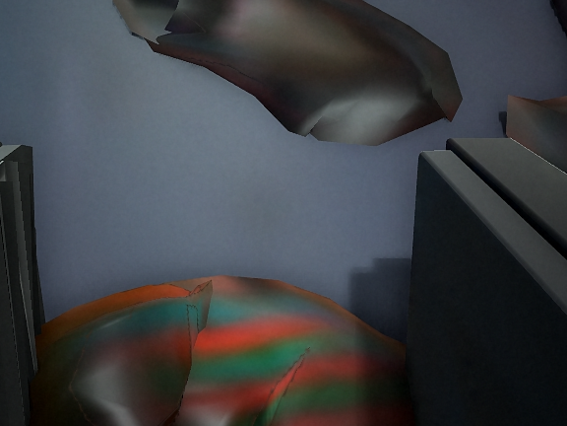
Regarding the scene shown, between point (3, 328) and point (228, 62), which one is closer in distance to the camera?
point (3, 328)

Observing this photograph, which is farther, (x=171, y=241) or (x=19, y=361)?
(x=171, y=241)

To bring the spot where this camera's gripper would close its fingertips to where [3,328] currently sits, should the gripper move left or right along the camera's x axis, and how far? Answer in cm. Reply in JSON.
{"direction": "left", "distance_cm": 1.8}

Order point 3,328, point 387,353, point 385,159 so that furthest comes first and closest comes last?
point 385,159, point 387,353, point 3,328

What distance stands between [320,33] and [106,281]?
1.92 inches

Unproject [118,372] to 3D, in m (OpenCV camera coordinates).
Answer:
(-0.016, 0.015, 0.076)

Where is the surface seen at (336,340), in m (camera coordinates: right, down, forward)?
(0.006, 0.014, 0.088)

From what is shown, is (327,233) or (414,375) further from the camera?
(327,233)

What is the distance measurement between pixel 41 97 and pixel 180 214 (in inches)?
1.15

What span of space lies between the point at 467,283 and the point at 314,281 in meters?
0.037

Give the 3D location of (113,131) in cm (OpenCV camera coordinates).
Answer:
(-2.3, -1.1, 11.2)

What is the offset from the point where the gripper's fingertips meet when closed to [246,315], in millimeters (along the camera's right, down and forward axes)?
(2, 5, 8)

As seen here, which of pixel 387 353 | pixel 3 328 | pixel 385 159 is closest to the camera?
pixel 3 328

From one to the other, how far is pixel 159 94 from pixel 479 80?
0.154ft

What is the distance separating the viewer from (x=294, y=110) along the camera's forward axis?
114mm

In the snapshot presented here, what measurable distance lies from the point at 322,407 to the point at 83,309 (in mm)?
26

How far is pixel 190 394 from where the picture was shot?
79 millimetres

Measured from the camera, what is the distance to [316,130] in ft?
0.370

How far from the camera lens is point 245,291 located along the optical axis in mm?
94

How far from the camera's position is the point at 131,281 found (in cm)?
9.8

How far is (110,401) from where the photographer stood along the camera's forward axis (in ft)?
0.245

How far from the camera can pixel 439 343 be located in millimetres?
72

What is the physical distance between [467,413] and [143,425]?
2.9cm

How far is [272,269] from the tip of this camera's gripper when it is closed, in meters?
0.017

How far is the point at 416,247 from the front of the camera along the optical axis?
8.1 cm

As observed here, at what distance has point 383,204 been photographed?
106mm

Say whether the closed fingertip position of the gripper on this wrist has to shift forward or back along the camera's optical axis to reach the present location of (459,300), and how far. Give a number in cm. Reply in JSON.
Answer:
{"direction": "back", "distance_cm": 1.7}
